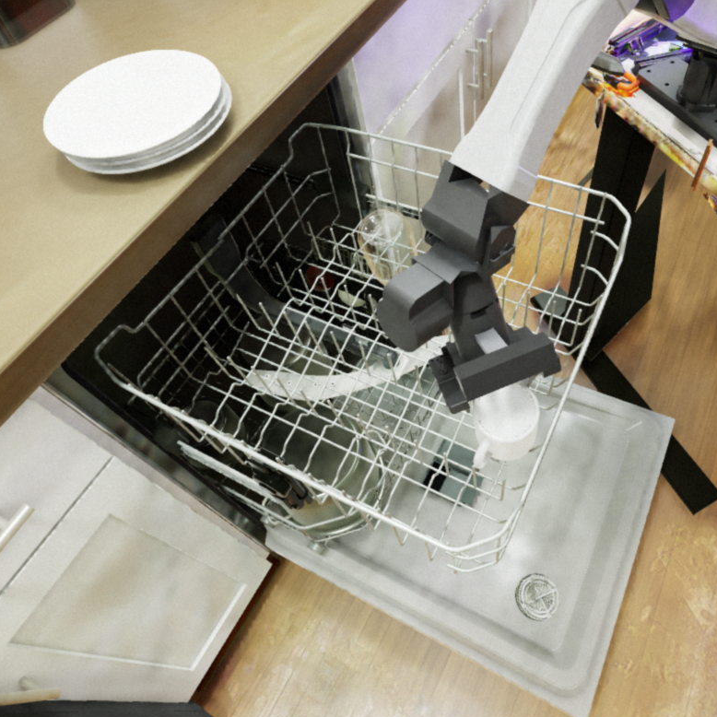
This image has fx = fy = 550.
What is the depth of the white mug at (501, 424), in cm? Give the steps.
Physical size: about 7.3 cm
Edge pixels: (474, 425), (538, 424)
Size in pixels = sqrt((538 - 474)^2 + (425 - 424)^2) = 64 px
Distance = focal length * physical size / size in pixels = 550 * 7.3 / 64 = 62.7 cm
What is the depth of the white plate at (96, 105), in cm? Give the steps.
Physical size: about 20.2 cm
Edge pixels: (45, 135), (218, 72)
Size in pixels = sqrt((218 - 45)^2 + (135 - 72)^2) = 184 px
Distance = focal length * physical size / size in pixels = 550 * 20.2 / 184 = 60.4 cm
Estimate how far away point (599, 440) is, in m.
1.133
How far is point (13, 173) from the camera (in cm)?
65.2
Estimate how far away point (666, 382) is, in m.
1.412
